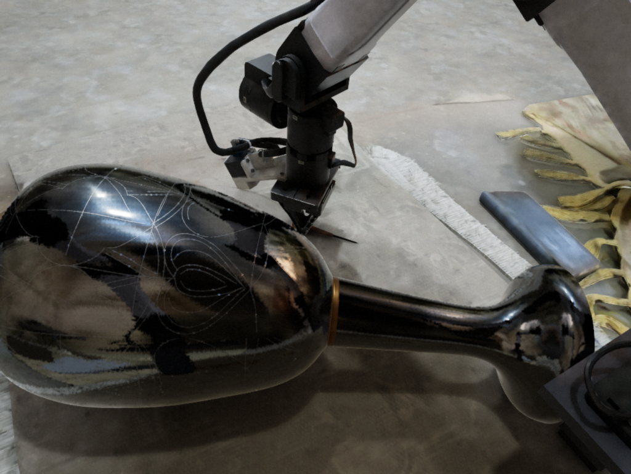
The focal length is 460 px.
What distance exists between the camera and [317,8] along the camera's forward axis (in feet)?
1.40

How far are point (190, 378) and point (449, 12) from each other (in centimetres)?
130.4

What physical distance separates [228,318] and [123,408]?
0.21 metres

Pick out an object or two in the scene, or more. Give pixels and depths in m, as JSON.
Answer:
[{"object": "dark black vase", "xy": [159, 325], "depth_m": 0.353}]

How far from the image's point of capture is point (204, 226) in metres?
0.38

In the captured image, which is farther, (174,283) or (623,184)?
(623,184)

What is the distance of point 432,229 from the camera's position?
0.69 metres

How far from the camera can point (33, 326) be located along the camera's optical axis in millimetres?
340

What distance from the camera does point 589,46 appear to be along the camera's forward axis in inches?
11.29

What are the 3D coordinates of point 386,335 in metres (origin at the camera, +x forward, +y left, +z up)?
(0.439, -0.067, -0.094)

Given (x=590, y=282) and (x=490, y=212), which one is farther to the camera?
(x=490, y=212)

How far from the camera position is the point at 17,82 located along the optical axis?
919 millimetres

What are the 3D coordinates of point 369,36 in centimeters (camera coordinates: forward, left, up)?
(41.1, -4.8, 17.9)

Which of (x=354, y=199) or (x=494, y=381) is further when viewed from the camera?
(x=354, y=199)

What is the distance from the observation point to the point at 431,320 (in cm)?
44.5

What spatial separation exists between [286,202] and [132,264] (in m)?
0.26

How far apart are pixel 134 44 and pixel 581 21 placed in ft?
3.36

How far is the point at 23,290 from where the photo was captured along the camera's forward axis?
0.34m
